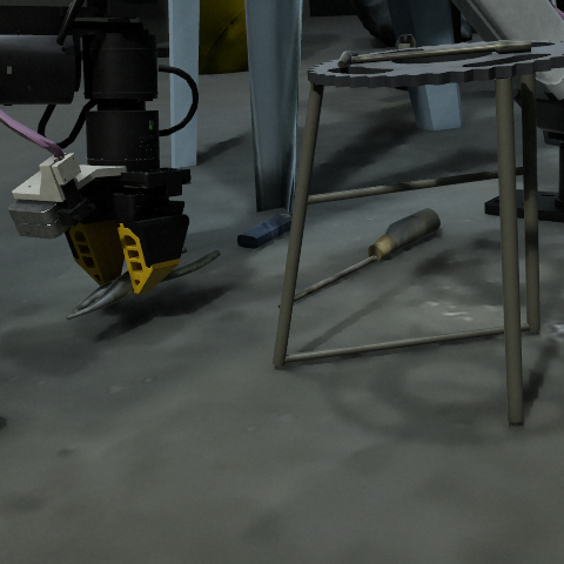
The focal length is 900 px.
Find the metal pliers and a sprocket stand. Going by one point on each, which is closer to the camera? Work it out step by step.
Metal pliers: at (101, 294), depth ≈ 70.9 cm
Sprocket stand: at (559, 51), depth ≈ 50.1 cm
Compare the depths: 50.1 < 70.9
Answer: sprocket stand
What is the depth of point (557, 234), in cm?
84.6
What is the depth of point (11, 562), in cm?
44.6
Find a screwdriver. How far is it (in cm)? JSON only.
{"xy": [421, 229], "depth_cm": 85.7}
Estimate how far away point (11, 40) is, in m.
0.648
